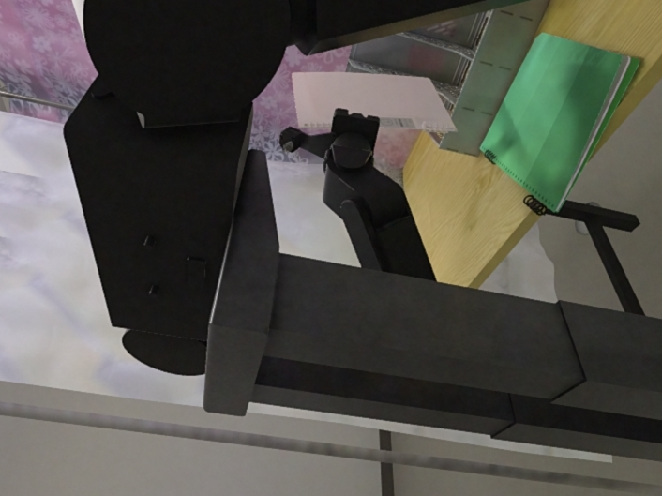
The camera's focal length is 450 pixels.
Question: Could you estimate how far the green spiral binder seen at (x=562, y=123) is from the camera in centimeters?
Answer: 68.0 cm.

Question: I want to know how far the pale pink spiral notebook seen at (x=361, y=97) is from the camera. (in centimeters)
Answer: 79.7 cm.

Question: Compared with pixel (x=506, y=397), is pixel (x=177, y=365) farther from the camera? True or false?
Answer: True.

